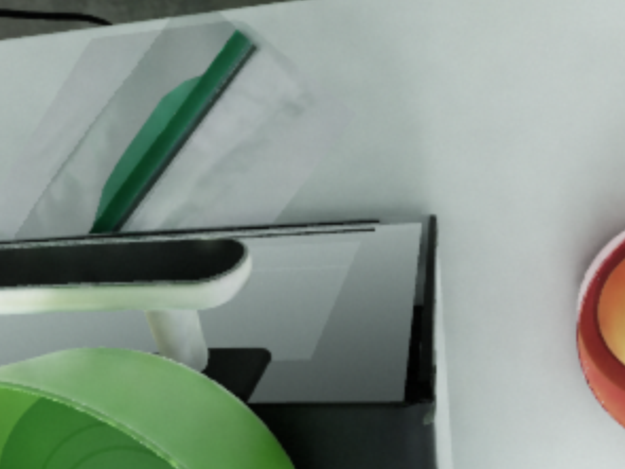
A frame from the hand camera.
The camera is separated from the surface at (556, 181) by 0.32 m.
From the viewpoint of this photo, the surface at (454, 240) is 0.34 m away.
From where the picture was taken, the surface at (412, 54) is about 0.33 m away.
